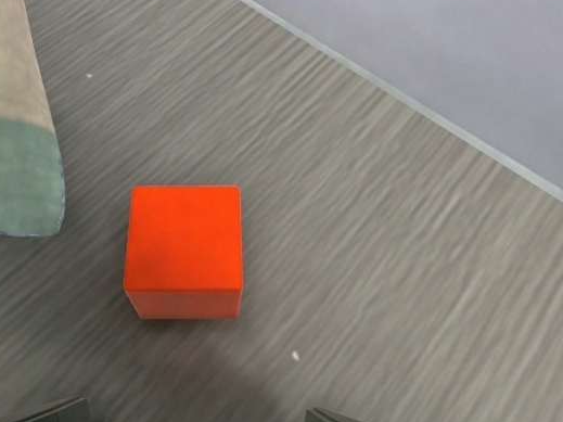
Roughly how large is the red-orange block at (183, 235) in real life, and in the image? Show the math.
Actual span ≈ 3.3 cm
Opposite edges: (183, 186), (183, 318)
Span in pixels = 318 − 186 = 132 px
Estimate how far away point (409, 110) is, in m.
0.155
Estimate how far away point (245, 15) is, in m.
0.176
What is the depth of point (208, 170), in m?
0.144
